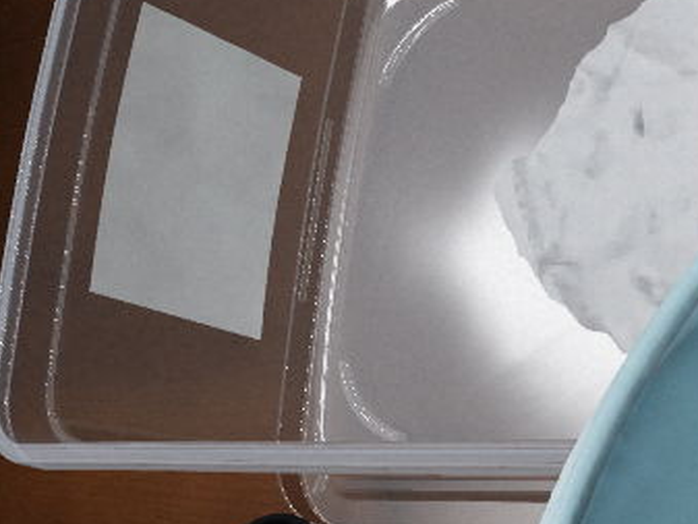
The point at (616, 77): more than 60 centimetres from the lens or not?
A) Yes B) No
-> B
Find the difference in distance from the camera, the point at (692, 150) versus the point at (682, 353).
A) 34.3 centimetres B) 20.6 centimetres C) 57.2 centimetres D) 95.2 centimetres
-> B
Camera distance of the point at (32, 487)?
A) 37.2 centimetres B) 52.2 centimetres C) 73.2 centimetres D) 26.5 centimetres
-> B
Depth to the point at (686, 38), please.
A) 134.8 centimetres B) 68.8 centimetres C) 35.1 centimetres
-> C
